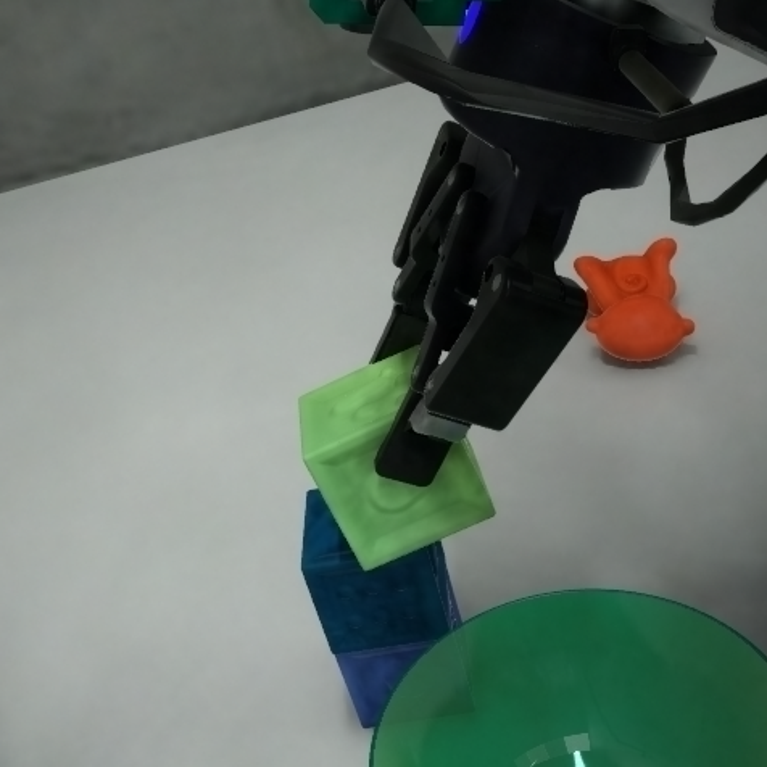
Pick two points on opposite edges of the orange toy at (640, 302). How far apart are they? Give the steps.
Real size ≈ 5.3 cm
Edge pixels: (591, 313), (674, 295)
Apparent size = √((674 − 591)² + (313 − 295)²) = 85 px
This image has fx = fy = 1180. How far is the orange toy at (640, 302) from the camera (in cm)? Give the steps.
Distance = focal length × real size ÷ apparent size = 1180 × 5.3 ÷ 85 = 73.6 cm
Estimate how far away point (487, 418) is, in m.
0.374
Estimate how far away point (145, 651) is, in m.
0.643
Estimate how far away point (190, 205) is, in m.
1.153
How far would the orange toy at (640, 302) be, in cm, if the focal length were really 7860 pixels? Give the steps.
Distance = focal length × real size ÷ apparent size = 7860 × 5.3 ÷ 85 = 490.1 cm
